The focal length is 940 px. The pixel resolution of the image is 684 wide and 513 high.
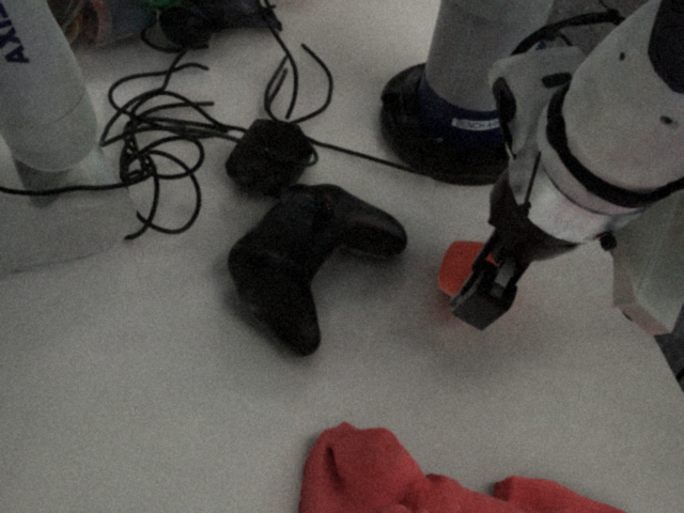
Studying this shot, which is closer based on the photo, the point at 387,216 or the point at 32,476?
the point at 32,476

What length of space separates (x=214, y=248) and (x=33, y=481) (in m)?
0.24

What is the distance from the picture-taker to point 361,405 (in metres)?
0.72

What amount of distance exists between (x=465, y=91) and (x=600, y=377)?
0.27m

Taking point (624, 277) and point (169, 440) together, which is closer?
point (624, 277)

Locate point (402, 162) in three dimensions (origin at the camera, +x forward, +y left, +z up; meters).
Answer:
(0.887, -0.057, 0.088)

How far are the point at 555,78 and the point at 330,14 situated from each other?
1.513ft

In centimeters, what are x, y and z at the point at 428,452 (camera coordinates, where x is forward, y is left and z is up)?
(70.6, -6.5, -14.7)

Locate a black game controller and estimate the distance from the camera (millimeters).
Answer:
(262, 258), 736 millimeters

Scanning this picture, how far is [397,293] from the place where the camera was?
0.79 meters

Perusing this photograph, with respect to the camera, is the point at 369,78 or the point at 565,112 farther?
the point at 369,78

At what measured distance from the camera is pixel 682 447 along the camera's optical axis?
731mm

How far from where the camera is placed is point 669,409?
75.0cm

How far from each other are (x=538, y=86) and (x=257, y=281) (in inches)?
10.35

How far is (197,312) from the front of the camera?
762 mm

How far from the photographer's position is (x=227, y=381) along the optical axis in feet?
2.38

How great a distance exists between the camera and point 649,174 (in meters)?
0.51

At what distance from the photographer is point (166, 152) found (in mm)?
865
